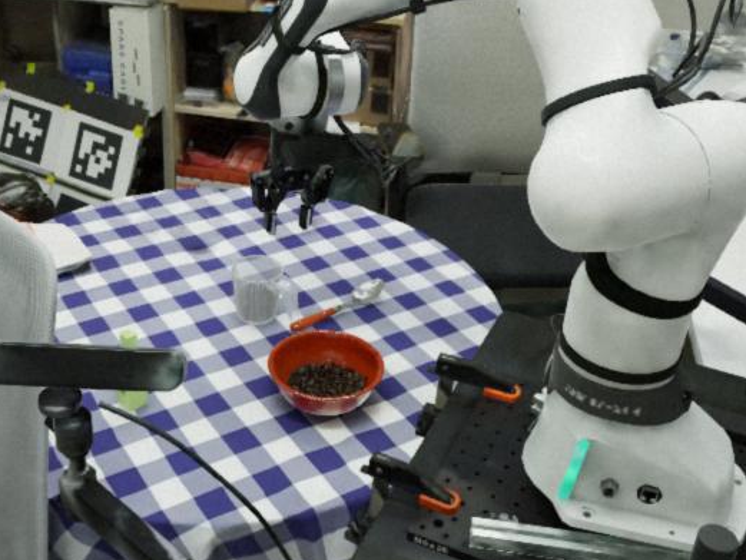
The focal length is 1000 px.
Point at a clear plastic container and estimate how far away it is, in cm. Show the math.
Location: (249, 298)
Opposite edges: (264, 254), (264, 323)
Size in pixels = 323 - 254 = 69 px
True size ~ 11.0 cm
Distance from the camera = focal length * true size / size in pixels = 1000 * 11.0 / 69 = 159.4 cm
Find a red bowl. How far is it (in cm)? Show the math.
Location: (315, 344)
Opposite edges: (269, 372), (383, 372)
Size in pixels = 383 - 269 = 114 px
True size ~ 15.9 cm
Distance from the camera = focal length * true size / size in pixels = 1000 * 15.9 / 114 = 139.5 cm
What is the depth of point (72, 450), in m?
0.722
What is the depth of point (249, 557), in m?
1.250
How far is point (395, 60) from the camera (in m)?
2.866
